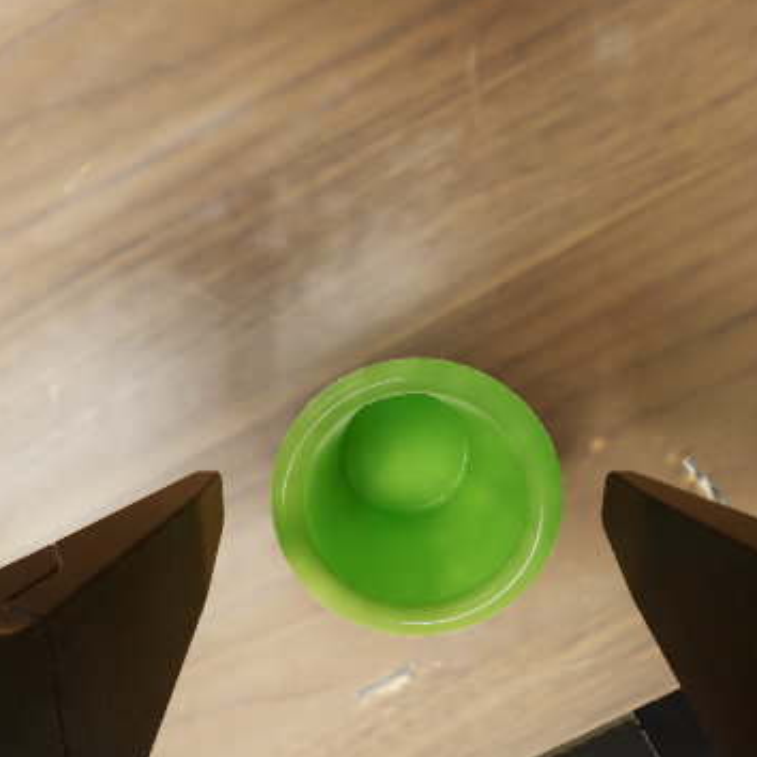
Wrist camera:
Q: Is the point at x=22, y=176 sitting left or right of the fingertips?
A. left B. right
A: A
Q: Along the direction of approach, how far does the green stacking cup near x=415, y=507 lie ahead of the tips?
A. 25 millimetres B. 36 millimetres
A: A
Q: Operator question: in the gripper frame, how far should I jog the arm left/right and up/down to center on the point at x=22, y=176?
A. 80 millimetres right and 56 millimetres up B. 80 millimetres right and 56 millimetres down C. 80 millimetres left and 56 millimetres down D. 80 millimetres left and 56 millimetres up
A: D
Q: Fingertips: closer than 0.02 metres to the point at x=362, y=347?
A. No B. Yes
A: A
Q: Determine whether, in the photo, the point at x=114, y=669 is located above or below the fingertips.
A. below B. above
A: A
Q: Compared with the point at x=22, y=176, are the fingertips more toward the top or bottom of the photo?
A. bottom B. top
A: A
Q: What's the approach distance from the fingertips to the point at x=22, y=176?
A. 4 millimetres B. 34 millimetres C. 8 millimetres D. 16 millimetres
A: B
